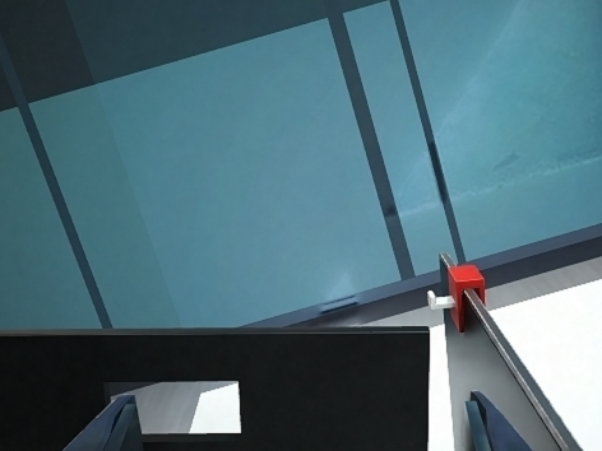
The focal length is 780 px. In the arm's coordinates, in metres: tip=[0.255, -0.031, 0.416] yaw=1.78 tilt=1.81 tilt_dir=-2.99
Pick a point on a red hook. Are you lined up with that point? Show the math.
Red hook: at (458, 282)
Where the gripper would land if lowered vertically: below the picture
Gap right in the picture ≈ 0.036 m
Gap up in the picture ≈ 0.285 m
Picture right, in the arm's axes = (cos(yaw), sin(yaw)) = (cos(1.78), sin(1.78)) = (-0.208, 0.978)
Picture up, in the arm's axes = (-sin(yaw), cos(yaw)) = (-0.978, -0.208)
Move = gap right × picture right + gap up × picture up = 0.036 × (-0.208, 0.978) + 0.285 × (-0.978, -0.208) = (-0.286, -0.024) m
Goal = tip + move = (0.255, -0.031) + (-0.286, -0.024) = (-0.031, -0.055) m
Length of the move = √((-0.286)² + (-0.024)²) = 0.287 m
Lined up (within 0.02 m)? 0.287 ≥ 0.02, so no
